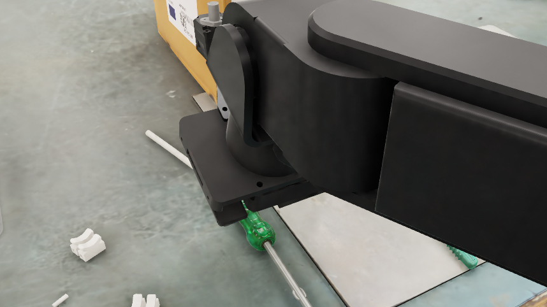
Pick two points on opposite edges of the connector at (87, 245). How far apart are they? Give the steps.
Physical size: about 1.9 cm
Opposite edges: (81, 235), (94, 255)
Size in the image = sqrt((94 - 81)^2 + (255 - 235)^2) = 24 px
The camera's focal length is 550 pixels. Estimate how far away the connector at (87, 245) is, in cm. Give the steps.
Distance = focal length * physical size / size in the image = 550 * 1.9 / 24 = 43.5 cm
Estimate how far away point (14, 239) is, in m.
0.443
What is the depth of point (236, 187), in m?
0.336
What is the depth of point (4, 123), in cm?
55.5
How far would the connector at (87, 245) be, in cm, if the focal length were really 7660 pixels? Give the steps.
Distance = focal length * physical size / size in the image = 7660 * 1.9 / 24 = 606.4 cm
